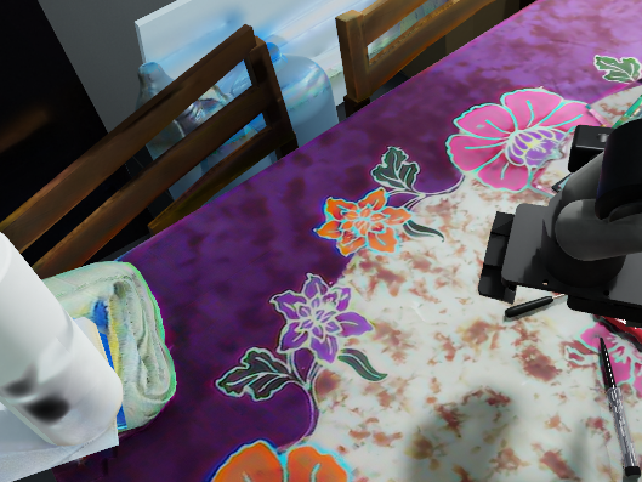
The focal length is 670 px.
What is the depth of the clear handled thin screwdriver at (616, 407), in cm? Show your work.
Actual size ≈ 13.3 cm
Endpoints: (600, 337), (634, 479)
Size in the image = √((634 - 600)² + (479 - 337)²) = 146 px
Depth = focal length · actual size / size in the image = 670 · 13.3 / 146 = 61.0 cm
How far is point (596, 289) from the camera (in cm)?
45.9
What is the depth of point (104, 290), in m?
0.707
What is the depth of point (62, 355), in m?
0.536
